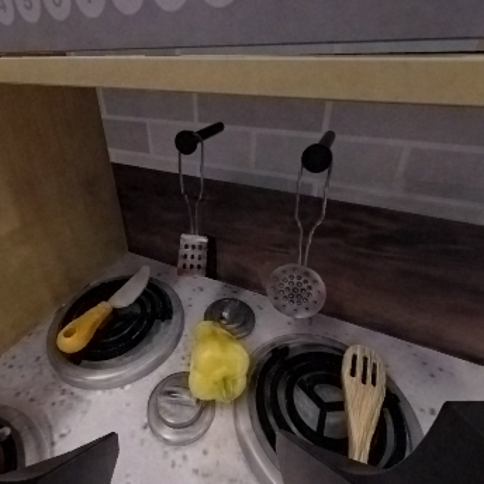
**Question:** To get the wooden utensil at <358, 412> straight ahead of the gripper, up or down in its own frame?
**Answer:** Down.

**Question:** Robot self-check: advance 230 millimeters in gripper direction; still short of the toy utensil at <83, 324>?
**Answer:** No.

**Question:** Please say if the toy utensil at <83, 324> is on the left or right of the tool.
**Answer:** Left.

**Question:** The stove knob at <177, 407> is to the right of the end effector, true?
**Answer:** No.

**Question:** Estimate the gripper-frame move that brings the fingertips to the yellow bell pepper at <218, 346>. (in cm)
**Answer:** Right by 1.4 centimeters, down by 1.2 centimeters, forward by 7.9 centimeters.

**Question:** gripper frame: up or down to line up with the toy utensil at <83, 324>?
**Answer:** Down.

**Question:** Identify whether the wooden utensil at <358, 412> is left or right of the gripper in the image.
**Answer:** Right.

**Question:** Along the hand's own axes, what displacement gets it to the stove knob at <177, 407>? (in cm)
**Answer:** Left by 1.7 centimeters, down by 5.9 centimeters, forward by 7.1 centimeters.

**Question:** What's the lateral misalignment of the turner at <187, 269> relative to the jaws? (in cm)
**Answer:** Left by 1.3 centimeters.

